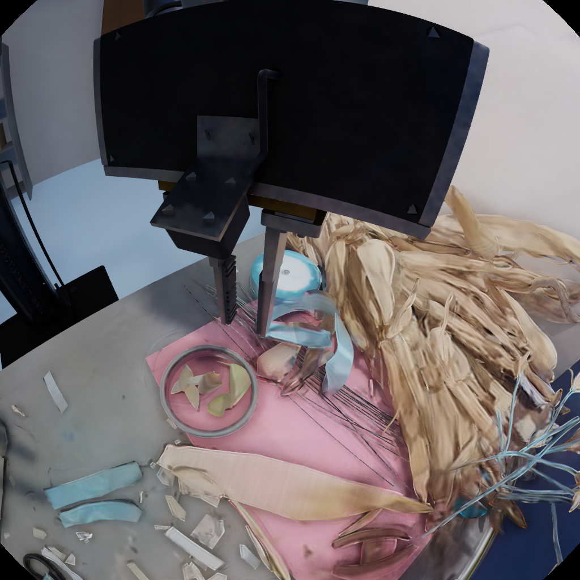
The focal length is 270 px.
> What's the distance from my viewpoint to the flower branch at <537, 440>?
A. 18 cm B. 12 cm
B.
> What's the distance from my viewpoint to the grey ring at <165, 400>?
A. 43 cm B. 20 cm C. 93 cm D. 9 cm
B.
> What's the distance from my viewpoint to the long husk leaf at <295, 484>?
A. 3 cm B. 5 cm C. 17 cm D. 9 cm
C.
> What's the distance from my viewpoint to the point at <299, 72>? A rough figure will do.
6 cm
